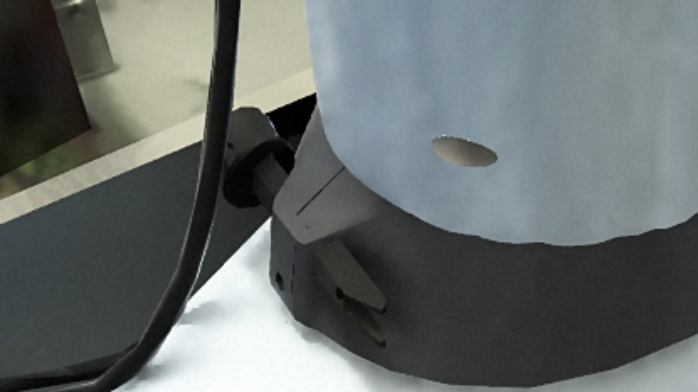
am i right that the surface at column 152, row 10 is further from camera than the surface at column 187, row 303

Yes

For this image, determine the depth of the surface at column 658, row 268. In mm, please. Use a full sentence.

From the lens, the surface at column 658, row 268 is about 247 mm away.

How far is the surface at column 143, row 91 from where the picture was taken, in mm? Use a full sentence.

From where the picture was taken, the surface at column 143, row 91 is about 1976 mm away.

